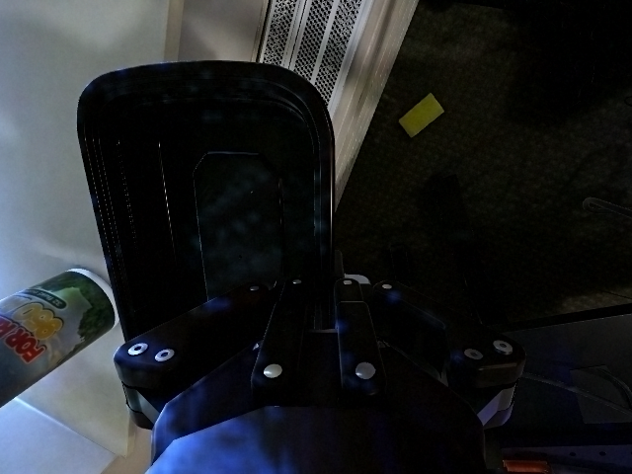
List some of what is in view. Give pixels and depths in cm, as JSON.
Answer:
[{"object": "yellow sponge", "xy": [415, 117], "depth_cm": 87.9}]

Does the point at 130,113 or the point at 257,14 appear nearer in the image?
the point at 130,113

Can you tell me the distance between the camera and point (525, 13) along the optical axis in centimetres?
74.8

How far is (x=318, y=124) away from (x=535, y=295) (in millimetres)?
1158

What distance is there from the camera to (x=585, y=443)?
29.7 centimetres

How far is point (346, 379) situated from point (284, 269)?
12.9 centimetres

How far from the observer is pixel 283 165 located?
0.596 feet

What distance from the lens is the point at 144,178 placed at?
0.201 m

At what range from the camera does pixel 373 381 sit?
0.076 m

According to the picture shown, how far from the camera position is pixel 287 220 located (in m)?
0.192

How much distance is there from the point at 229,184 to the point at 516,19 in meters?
0.961

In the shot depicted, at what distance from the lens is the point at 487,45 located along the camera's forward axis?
793 mm

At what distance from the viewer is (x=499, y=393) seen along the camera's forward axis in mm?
88

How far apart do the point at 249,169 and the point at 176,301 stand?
0.126 meters

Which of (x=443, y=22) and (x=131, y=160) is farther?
(x=443, y=22)

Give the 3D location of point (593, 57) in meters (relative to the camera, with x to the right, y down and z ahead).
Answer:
(0.698, -0.449, 0.732)

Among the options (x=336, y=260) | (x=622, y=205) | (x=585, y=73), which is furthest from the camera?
(x=622, y=205)

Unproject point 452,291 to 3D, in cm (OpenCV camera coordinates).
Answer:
(49.2, 19.7, 106.1)
